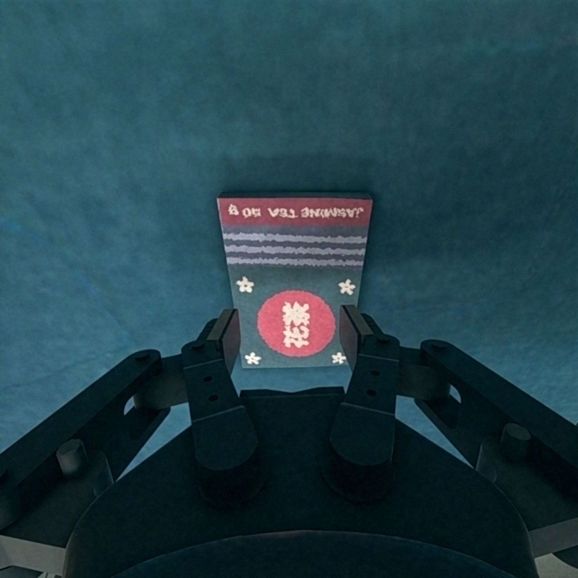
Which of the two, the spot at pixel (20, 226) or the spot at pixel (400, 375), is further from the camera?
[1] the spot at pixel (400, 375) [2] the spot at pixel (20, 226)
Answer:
2
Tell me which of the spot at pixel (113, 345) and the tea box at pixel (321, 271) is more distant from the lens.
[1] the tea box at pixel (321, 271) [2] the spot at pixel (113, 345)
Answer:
2
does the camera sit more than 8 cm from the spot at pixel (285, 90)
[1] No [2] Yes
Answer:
2
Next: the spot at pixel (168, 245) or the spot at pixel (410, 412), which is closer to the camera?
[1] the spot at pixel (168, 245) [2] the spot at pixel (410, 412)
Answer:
1
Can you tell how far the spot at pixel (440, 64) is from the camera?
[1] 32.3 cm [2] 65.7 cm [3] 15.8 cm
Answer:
3
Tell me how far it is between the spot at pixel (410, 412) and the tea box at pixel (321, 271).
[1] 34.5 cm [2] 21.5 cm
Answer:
2
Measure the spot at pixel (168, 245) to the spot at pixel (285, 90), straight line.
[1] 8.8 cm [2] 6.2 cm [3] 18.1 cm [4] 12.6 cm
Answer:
4
